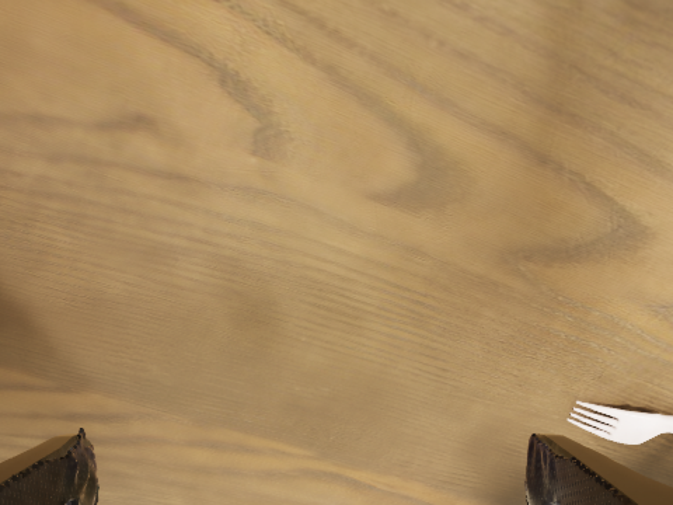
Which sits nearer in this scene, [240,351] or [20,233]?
[20,233]

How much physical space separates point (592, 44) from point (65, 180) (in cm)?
22.9

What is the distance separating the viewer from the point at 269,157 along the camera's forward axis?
0.999 feet

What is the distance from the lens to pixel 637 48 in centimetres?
27.1

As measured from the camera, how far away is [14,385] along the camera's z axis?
0.395 metres

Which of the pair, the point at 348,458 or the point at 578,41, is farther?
the point at 348,458

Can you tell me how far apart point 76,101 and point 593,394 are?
30.9 cm

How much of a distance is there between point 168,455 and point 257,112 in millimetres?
240

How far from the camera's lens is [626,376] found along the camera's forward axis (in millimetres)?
386

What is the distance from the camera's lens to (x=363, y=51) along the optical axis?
275 millimetres

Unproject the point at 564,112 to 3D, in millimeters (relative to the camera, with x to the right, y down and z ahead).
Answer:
(95, -58, 289)

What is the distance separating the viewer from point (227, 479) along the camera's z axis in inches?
17.60

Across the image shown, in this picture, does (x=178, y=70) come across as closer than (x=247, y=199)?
Yes

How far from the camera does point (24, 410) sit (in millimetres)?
408

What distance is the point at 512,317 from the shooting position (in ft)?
1.180

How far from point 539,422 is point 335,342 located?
13.7cm

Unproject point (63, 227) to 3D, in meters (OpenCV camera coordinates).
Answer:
(-0.126, -0.011, 0.329)
